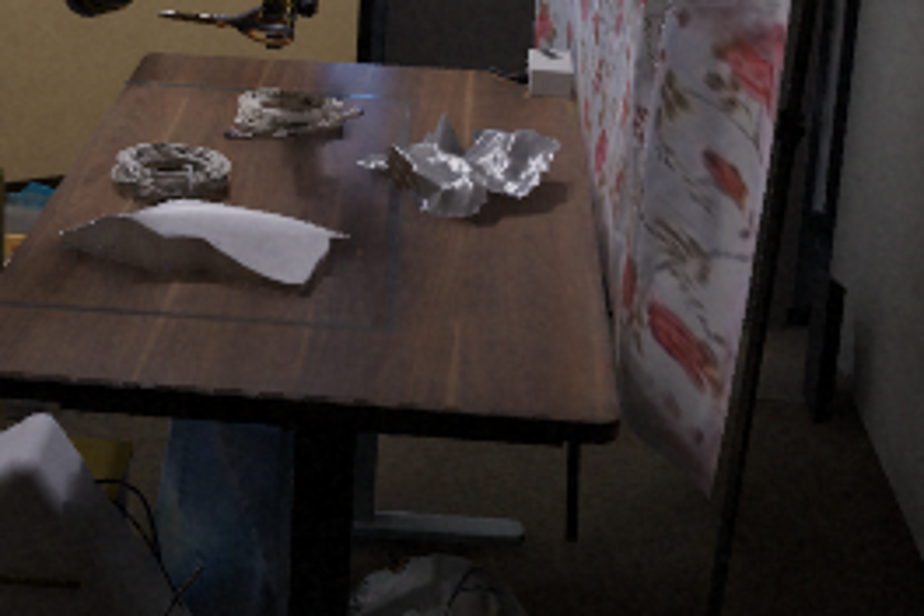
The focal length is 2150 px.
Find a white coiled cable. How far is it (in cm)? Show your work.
Pixel: (197, 180)
Opposite edges: (112, 171), (226, 171)
Size in pixels = 226 - 112 = 114 px
Physical size: about 16.2 cm
Distance = focal length * physical size / size in pixels = 2150 * 16.2 / 114 = 305.5 cm
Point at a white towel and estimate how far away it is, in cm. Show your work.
Pixel: (159, 236)
Opposite edges: (91, 222), (325, 258)
Size in pixels = sqrt((325 - 91)^2 + (258 - 222)^2) = 237 px
Physical size: about 29.8 cm
Distance = focal length * physical size / size in pixels = 2150 * 29.8 / 237 = 270.3 cm
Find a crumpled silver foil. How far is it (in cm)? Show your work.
Pixel: (498, 159)
Opposite edges: (385, 153), (538, 183)
Size in pixels = sqrt((538 - 385)^2 + (183 - 153)^2) = 156 px
Physical size: about 21.6 cm
Distance = focal length * physical size / size in pixels = 2150 * 21.6 / 156 = 297.7 cm
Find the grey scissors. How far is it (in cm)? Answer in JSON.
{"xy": [239, 22], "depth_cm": 314.2}
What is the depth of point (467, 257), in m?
2.753
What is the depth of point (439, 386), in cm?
234.3
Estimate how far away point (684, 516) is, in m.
4.004
